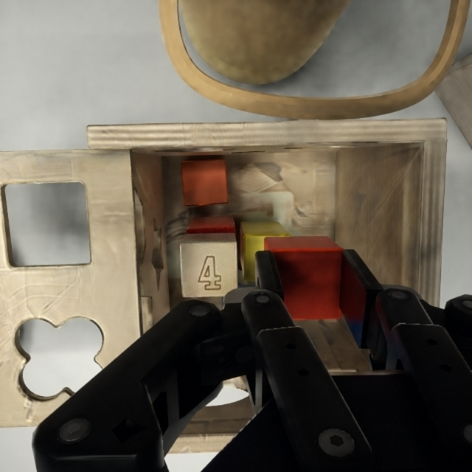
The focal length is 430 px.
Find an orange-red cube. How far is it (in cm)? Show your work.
Pixel: (197, 178)
Opposite edges: (182, 184), (227, 180)
Apparent size = √((227 - 182)² + (184 - 180)²) = 45 px
True size ≈ 2.9 cm
Distance = focal length × true size / apparent size = 430 × 2.9 / 45 = 27.7 cm
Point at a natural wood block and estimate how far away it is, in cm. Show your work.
Pixel: (217, 256)
Opposite edges: (207, 233), (209, 296)
Apparent size = √((209 - 207)² + (296 - 233)²) = 63 px
True size ≈ 3.6 cm
Distance = focal length × true size / apparent size = 430 × 3.6 / 63 = 24.6 cm
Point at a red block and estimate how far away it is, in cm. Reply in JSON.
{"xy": [219, 226], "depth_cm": 25.3}
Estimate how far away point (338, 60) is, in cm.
29.6
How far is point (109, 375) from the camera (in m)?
0.09
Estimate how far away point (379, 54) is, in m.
0.30
